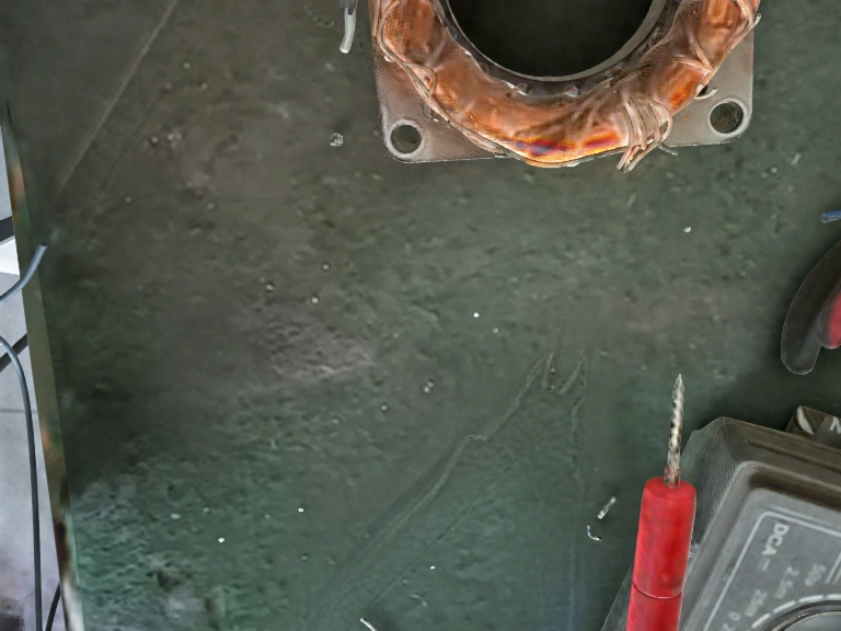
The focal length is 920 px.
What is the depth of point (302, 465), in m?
0.255
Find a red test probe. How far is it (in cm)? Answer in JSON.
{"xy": [659, 578], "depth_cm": 15.3}
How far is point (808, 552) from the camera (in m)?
0.208
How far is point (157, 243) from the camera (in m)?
0.237
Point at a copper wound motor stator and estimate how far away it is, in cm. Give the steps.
Pixel: (417, 35)
Edges: (376, 85), (752, 85)
Span in pixels = 752 - 376 = 376 px
Physical span ≈ 7.3 cm
Depth = focal length * physical span / span in pixels = 920 * 7.3 / 376 = 17.9 cm
